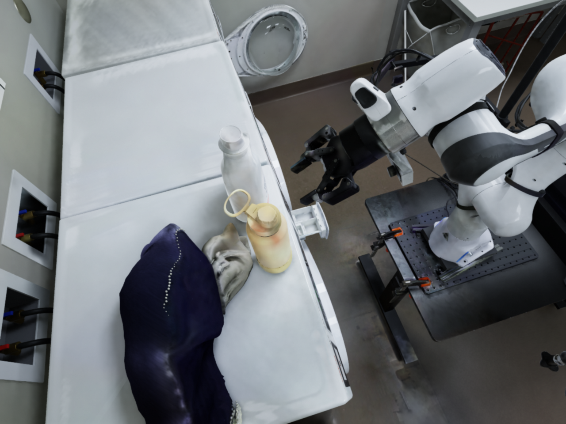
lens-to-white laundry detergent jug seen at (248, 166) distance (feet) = 2.5
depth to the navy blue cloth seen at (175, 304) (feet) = 2.3
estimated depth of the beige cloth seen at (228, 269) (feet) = 2.8
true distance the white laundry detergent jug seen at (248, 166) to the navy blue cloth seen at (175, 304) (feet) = 1.1
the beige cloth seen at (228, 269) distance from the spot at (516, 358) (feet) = 5.7
